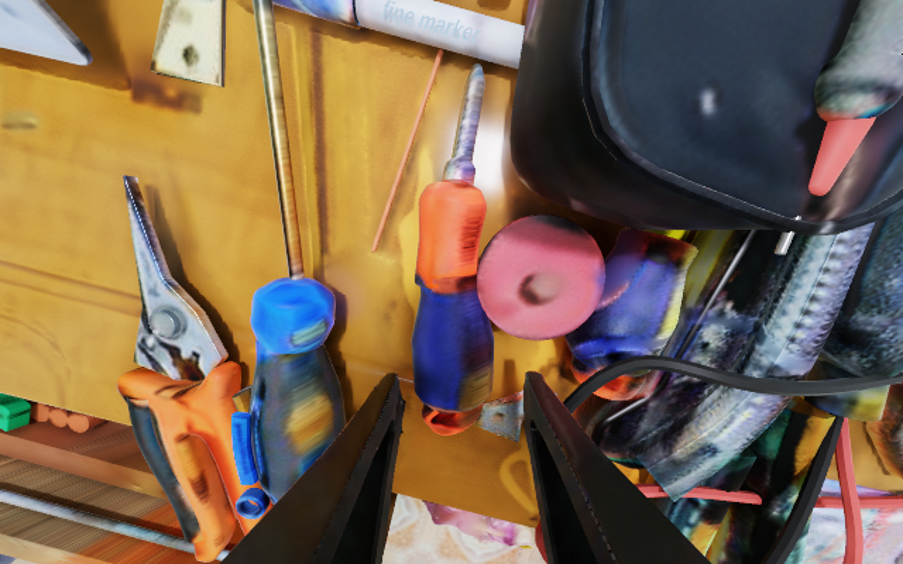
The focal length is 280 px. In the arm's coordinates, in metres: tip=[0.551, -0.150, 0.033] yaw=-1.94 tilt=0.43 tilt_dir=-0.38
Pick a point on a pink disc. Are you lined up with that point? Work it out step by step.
Pink disc: pixel (556, 270)
Spot straight below the gripper: (460, 349)
Offset right in the image: about 0.033 m
Offset up in the image: about 0.040 m
Image right, in the arm's axes = (cos(yaw), sin(yaw)) = (cos(-1.94), sin(-1.94)) = (-0.361, -0.933)
Image up, in the arm's axes = (-sin(yaw), cos(yaw)) = (0.933, -0.361)
Move = offset right * image right + offset up * image up = 0.033 * (-0.361, -0.933) + 0.040 * (0.933, -0.361) = (0.025, -0.045) m
Goal = tip + move = (0.551, -0.150) + (0.025, -0.045) = (0.576, -0.195) m
Distance to move = sqrt(0.025^2 + (-0.045)^2) = 0.051 m
Lined up (within 0.02 m)? 0.051 >= 0.02, so no
